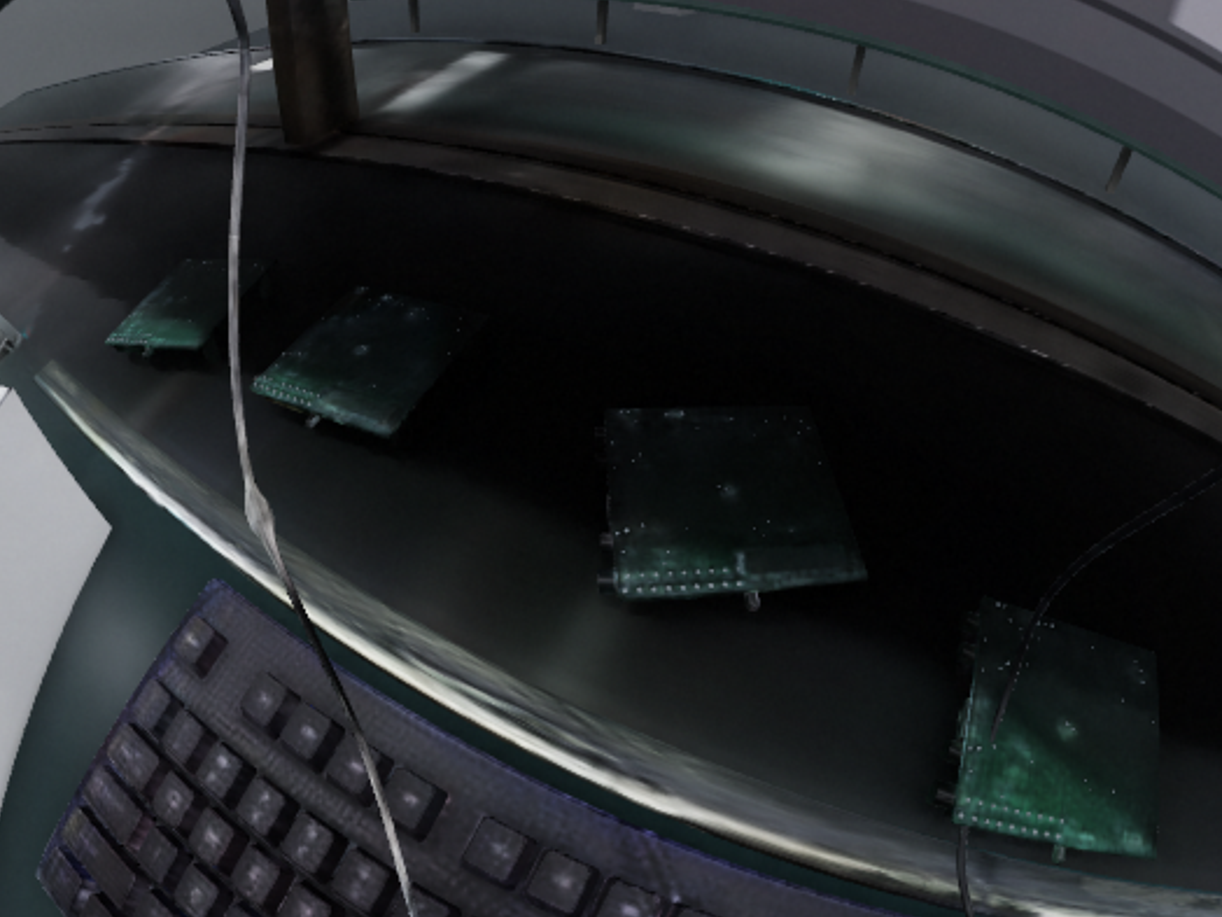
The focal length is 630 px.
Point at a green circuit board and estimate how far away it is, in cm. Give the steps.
Position in the image: (663, 502)
Edge pixels: (606, 510), (843, 506)
Size in pixels = √((843 − 606)² + (510 − 506)²) = 237 px
Physical size ≈ 9.2 cm
Depth = focal length × physical size ÷ size in pixels = 630 × 9.2 ÷ 237 = 24.5 cm
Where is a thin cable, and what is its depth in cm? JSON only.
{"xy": [267, 526], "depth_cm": 10.2}
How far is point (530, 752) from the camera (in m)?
0.18
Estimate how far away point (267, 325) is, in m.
0.32
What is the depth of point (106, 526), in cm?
20.3
